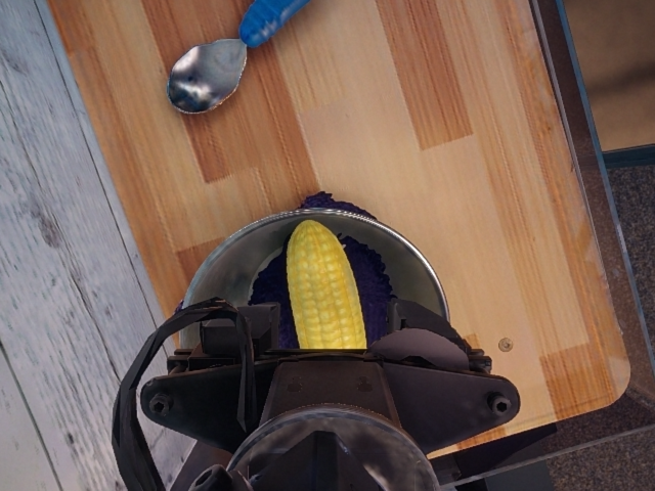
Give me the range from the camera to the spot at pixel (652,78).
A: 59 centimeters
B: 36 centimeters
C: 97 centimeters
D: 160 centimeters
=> A
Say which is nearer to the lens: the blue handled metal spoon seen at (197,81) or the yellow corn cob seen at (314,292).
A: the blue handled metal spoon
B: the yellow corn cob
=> B
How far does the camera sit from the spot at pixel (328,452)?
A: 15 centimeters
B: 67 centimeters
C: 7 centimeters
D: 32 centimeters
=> C
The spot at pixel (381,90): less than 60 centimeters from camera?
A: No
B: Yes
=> B
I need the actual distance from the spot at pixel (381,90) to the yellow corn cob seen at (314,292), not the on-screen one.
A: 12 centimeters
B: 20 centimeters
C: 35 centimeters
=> A
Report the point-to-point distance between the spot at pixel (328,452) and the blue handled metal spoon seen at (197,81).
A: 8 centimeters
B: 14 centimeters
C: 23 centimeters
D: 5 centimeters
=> C
